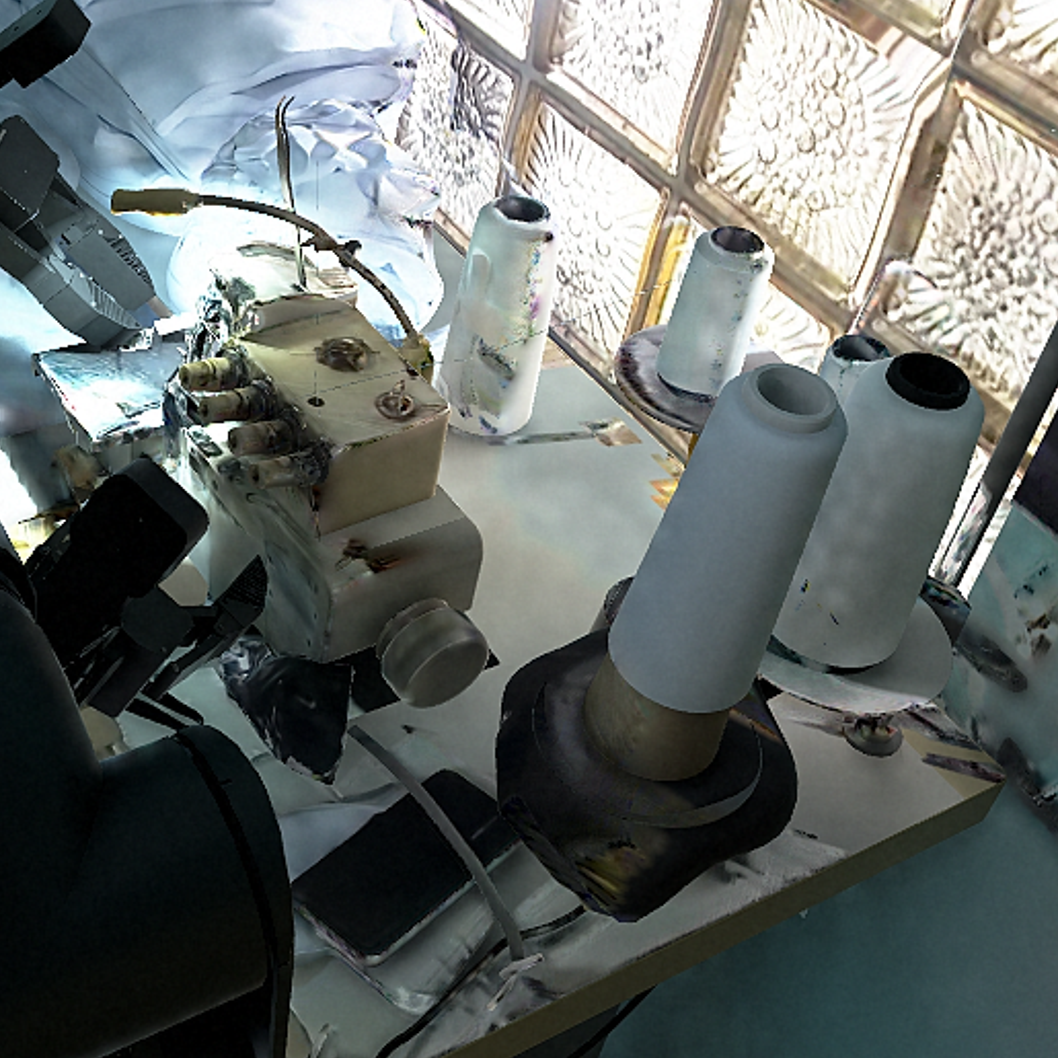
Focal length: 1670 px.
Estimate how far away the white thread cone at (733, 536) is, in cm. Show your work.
True size ≈ 6.0 cm
Endpoints: (667, 506), (796, 565)
Size in the image = √((796 - 667)² + (565 - 506)²) = 142 px
Distance = focal length × true size / size in the image = 1670 × 6.0 / 142 = 70.6 cm
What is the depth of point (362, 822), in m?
0.945
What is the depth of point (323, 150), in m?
1.236
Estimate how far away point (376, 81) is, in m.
1.373
